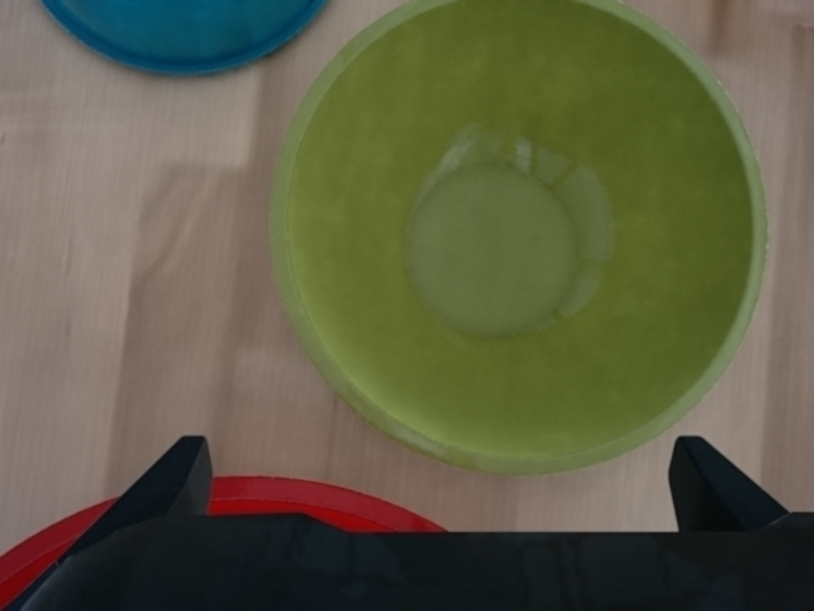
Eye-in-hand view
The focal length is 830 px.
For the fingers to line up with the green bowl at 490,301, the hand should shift three centimetres right.
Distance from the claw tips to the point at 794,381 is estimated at thirty centimetres.
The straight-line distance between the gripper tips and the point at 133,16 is twenty-nine centimetres.
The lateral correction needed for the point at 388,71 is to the left.
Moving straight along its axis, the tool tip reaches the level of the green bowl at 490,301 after twenty-one centimetres.
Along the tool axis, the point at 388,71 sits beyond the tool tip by twenty-two centimetres.
